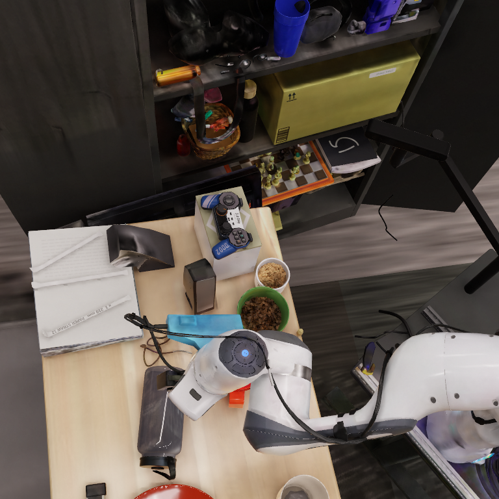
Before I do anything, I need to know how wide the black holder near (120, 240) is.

0.4 feet

